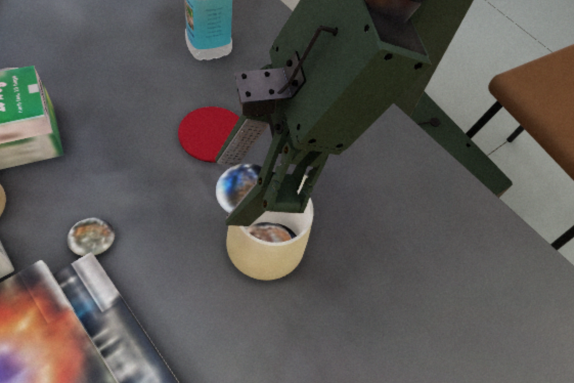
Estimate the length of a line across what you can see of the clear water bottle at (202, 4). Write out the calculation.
Real size ≈ 6.0 cm
Edges: (185, 4), (232, 4)
Size in pixels = 232 − 185 = 47 px
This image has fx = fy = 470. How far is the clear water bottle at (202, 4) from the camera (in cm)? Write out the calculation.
Depth = focal length × real size / size in pixels = 470 × 6.0 / 47 = 60.0 cm
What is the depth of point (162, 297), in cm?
49.5
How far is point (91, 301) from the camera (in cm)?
45.6
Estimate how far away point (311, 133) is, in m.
0.30
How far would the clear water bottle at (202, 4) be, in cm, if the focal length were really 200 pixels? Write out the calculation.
Depth = focal length × real size / size in pixels = 200 × 6.0 / 47 = 25.5 cm
